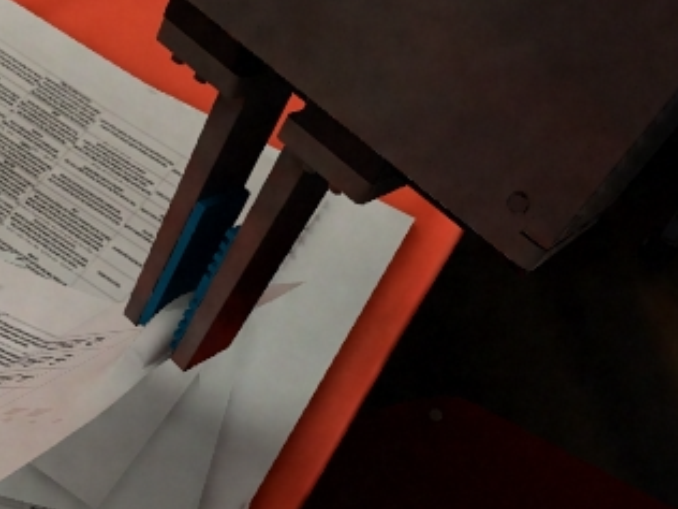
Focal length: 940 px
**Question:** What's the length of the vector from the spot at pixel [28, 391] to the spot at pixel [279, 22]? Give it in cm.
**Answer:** About 15 cm

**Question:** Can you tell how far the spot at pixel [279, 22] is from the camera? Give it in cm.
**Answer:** About 21 cm

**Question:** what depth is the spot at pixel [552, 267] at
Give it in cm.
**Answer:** About 138 cm

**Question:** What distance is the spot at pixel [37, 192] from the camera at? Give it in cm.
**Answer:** About 51 cm

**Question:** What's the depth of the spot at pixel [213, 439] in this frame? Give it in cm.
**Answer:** About 46 cm

